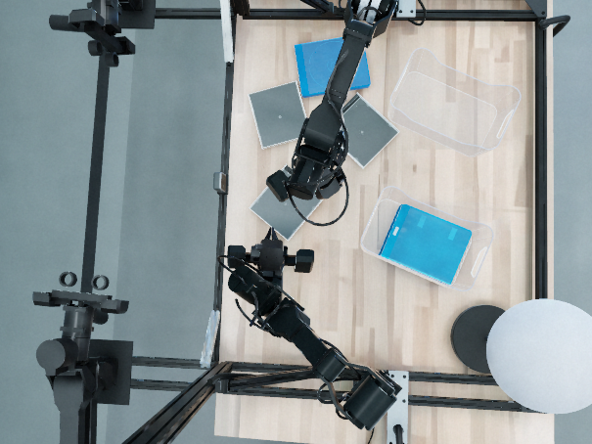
**ok so the white globe lamp near (569,343) and the clear plastic bin near (374,228), which one is further away from the camera in this shot
A) the clear plastic bin
B) the white globe lamp**
A

**ok so pixel (487,172) and pixel (74,318), which one is further away from the camera in this shot
A) pixel (487,172)
B) pixel (74,318)**
A

**ok so pixel (186,376) and the dark jewel case near (282,118), which one is further away from the camera in this shot
A) the dark jewel case near (282,118)
B) pixel (186,376)**
B

**ok so pixel (65,218) and the blue jewel case near (445,246), which one is further away from the camera in this shot
A) pixel (65,218)
B) the blue jewel case near (445,246)**
A

**What's the camera depth reading for pixel (216,353)?
A) 0.57 metres
B) 0.13 metres
C) 1.22 metres
D) 0.27 metres**
C

**Checking: how far is pixel (328,410) from my camera right now?
A) 0.66 metres
B) 0.20 metres
C) 0.37 metres
D) 1.20 metres**
D

**Is pixel (332,228) less than 1 metre out from the lens?
A) No
B) Yes**
A

